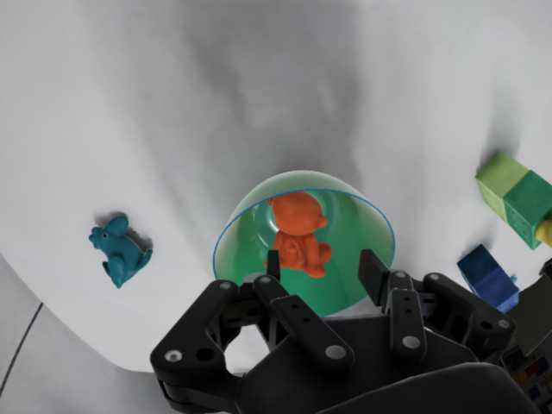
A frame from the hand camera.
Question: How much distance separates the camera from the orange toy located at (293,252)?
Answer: about 24.8 cm

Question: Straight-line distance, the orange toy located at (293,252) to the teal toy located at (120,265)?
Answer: about 19.0 cm

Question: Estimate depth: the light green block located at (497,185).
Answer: about 22.5 cm

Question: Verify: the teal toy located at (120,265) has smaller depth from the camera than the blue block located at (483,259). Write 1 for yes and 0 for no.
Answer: 1

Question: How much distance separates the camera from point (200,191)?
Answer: about 25.9 cm

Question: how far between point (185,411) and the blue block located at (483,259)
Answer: about 42.4 cm

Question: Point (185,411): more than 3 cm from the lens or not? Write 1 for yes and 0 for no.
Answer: 1

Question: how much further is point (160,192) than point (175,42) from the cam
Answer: about 7.9 cm

